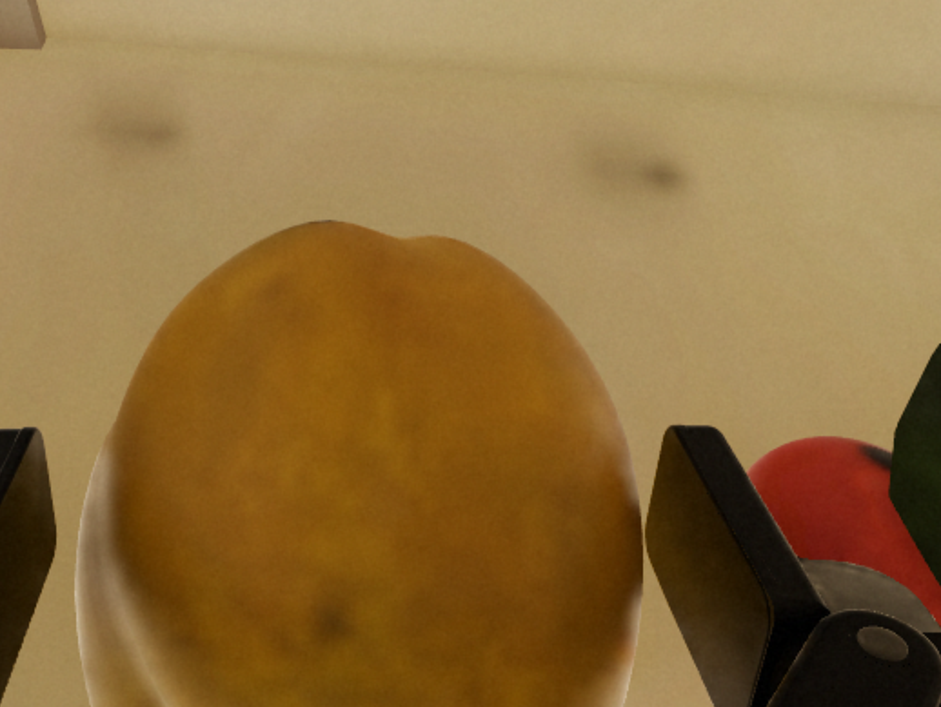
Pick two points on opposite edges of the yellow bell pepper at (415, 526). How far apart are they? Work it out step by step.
Real span: about 7.5 cm
Opposite edges: (78, 531), (641, 523)
Span in pixels = sqrt((641 - 78)^2 + (531 - 523)^2) = 563 px
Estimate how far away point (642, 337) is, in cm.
21.2
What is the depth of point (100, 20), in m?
0.263
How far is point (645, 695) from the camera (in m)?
0.169
